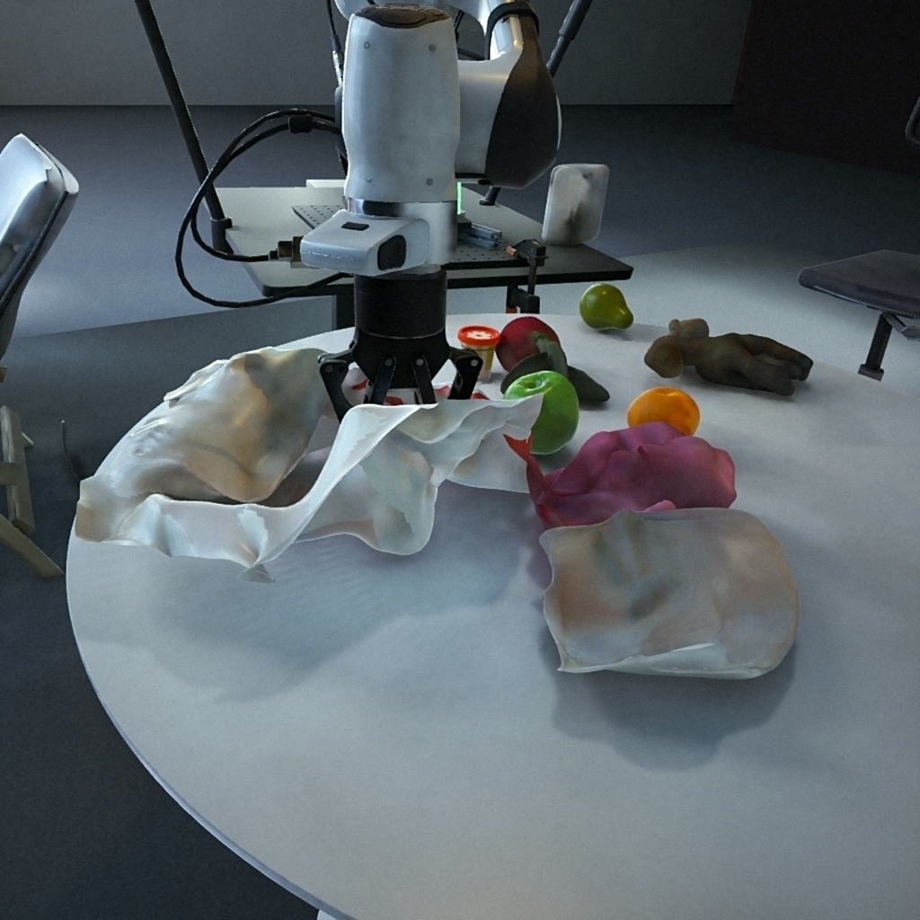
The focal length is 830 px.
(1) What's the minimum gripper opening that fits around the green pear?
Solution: From the image, the width of the green pear is estimated at 0.067 m.
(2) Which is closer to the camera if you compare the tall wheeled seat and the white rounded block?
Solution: The nearer to the camera, of the tall wheeled seat and the white rounded block, is the white rounded block.
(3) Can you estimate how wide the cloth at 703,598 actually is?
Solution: The estimated width of the cloth at 703,598 is 0.192 m.
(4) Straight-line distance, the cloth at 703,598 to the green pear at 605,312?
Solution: The real-world distance between the cloth at 703,598 and the green pear at 605,312 is approximately 0.657 m.
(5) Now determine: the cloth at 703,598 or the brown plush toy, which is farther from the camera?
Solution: Of the two, the cloth at 703,598 and the brown plush toy, the farther is the brown plush toy.
